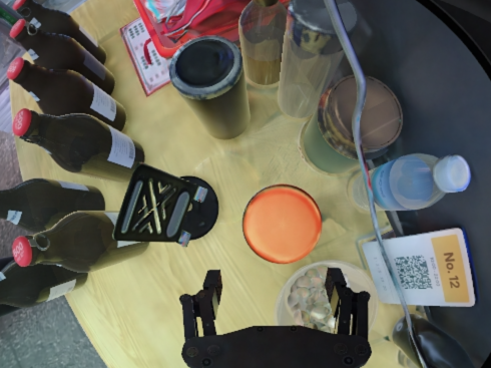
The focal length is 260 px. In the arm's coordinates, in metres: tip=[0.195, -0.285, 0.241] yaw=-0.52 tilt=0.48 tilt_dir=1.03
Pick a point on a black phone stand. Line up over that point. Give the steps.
Black phone stand: at (178, 216)
Going straight down, the gripper lands at: (269, 241)
Offset right in the image ~ -0.098 m
Offset up in the image ~ 0.042 m
Image right, in the arm's axes = (cos(yaw), sin(yaw)) = (cos(-0.52), sin(-0.52)) = (0.868, -0.497)
Image up, in the arm's axes = (-sin(yaw), cos(yaw)) = (0.497, 0.868)
Move = offset right * image right + offset up * image up = -0.098 * (0.868, -0.497) + 0.042 * (0.497, 0.868) = (-0.064, 0.085) m
Goal = tip + move = (0.195, -0.285) + (-0.064, 0.085) = (0.131, -0.200) m
Distance to move = sqrt((-0.064)**2 + 0.085**2) = 0.106 m
Lined up before moving (within 0.02 m)? 0.106 >= 0.02, so no
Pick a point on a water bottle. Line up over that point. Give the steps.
Water bottle: at (406, 180)
Going straight down, the gripper lands at: (269, 241)
Offset right in the image ~ 0.133 m
Offset up in the image ~ 0.073 m
Image right, in the arm's axes = (cos(yaw), sin(yaw)) = (cos(-0.52), sin(-0.52)) = (0.868, -0.497)
Image up, in the arm's axes = (-sin(yaw), cos(yaw)) = (0.497, 0.868)
Move = offset right * image right + offset up * image up = 0.133 * (0.868, -0.497) + 0.073 * (0.497, 0.868) = (0.152, -0.003) m
Goal = tip + move = (0.195, -0.285) + (0.152, -0.003) = (0.347, -0.288) m
Distance to move = sqrt(0.152**2 + (-0.003)**2) = 0.152 m
Lined up before moving (within 0.02 m)? 0.152 >= 0.02, so no
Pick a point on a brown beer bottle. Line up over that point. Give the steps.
Brown beer bottle: at (68, 237)
Going straight down, the gripper lands at: (269, 241)
Offset right in the image ~ -0.205 m
Offset up in the image ~ 0.023 m
Image right, in the arm's axes = (cos(yaw), sin(yaw)) = (cos(-0.52), sin(-0.52)) = (0.868, -0.497)
Image up, in the arm's axes = (-sin(yaw), cos(yaw)) = (0.497, 0.868)
Move = offset right * image right + offset up * image up = -0.205 * (0.868, -0.497) + 0.023 * (0.497, 0.868) = (-0.167, 0.122) m
Goal = tip + move = (0.195, -0.285) + (-0.167, 0.122) = (0.028, -0.163) m
Distance to move = sqrt((-0.167)**2 + 0.122**2) = 0.207 m
Lined up before moving (within 0.02 m)? 0.207 >= 0.02, so no
